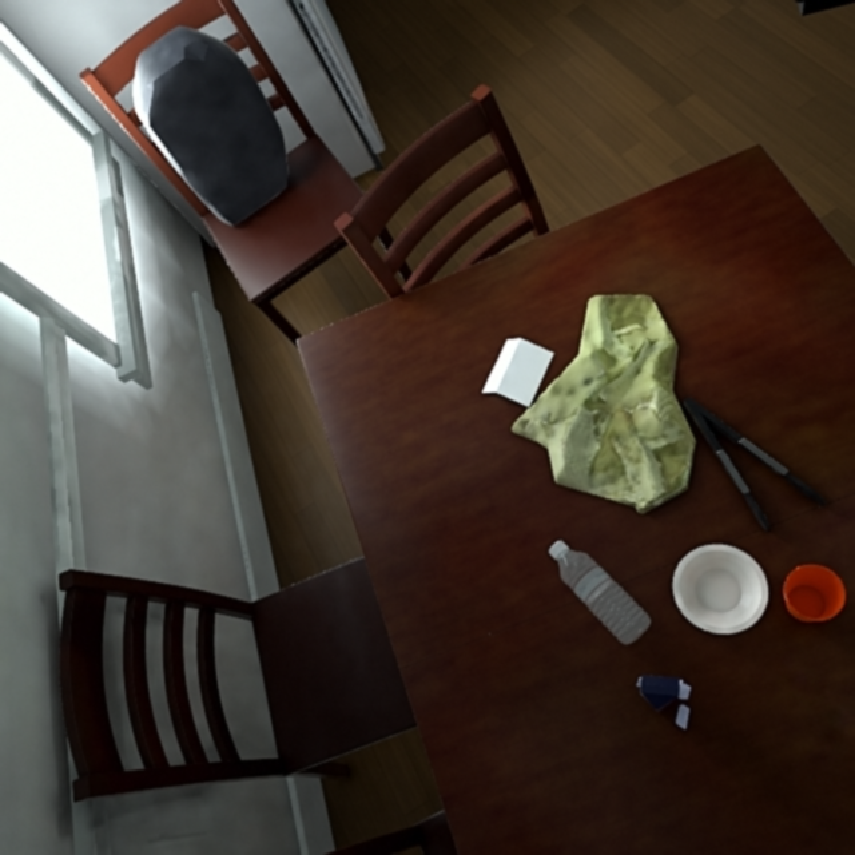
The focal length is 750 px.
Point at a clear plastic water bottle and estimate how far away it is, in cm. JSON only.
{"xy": [615, 604], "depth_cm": 118.6}
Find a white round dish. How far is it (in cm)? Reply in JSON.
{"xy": [740, 593], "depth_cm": 118.8}
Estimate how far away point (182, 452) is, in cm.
211.0
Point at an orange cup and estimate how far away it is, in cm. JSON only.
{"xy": [828, 592], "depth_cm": 112.7}
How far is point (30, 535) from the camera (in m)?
1.41
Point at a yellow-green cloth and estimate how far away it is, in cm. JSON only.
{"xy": [627, 380], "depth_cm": 137.5}
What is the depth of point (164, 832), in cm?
141.6
